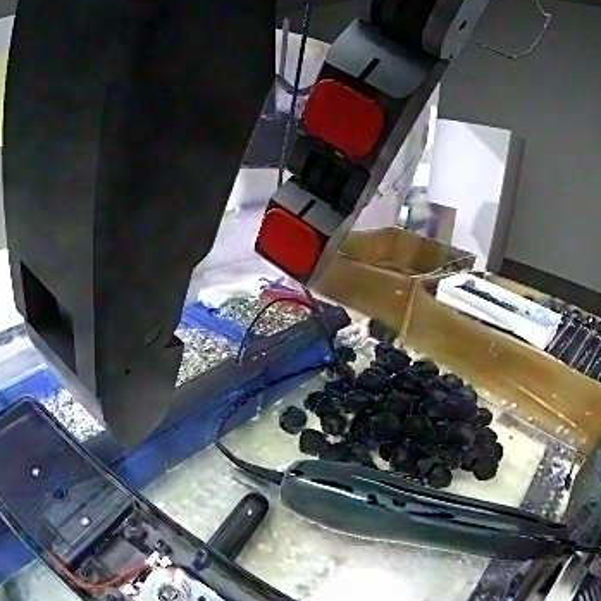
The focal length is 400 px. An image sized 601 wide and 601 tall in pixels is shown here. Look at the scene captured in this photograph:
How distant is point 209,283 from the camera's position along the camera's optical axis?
522 mm

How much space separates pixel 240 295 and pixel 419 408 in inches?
9.20

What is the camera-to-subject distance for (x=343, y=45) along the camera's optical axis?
0.14 m

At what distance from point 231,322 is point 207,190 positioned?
35.6 cm

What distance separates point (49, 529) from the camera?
164mm

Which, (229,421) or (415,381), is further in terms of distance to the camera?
(415,381)

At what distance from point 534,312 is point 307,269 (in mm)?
382

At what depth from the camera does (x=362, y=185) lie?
6.96 inches

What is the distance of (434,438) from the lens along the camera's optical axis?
34.8cm

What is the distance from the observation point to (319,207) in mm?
196

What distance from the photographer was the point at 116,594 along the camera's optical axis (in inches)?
6.08

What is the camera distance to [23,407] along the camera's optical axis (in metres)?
0.22

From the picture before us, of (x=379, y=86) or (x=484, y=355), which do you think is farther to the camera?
(x=484, y=355)

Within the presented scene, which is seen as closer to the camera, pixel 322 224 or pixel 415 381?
pixel 322 224

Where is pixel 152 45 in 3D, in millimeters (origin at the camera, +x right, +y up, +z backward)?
(-18, 32, -40)

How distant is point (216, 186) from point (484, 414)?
1.317 ft

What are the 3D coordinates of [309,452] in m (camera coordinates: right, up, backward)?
(0.007, -0.136, -0.337)
